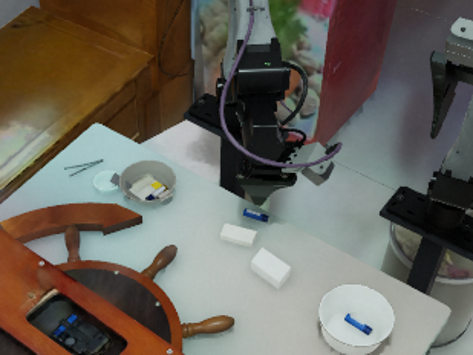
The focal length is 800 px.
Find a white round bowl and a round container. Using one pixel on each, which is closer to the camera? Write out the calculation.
White round bowl: pixel (352, 294), depth ≈ 133.7 cm
Round container: pixel (169, 176), depth ≈ 155.0 cm
Compare the depths: 133.7 < 155.0
Answer: white round bowl
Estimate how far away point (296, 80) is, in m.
2.09
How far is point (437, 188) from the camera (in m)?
1.34
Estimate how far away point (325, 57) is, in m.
1.97
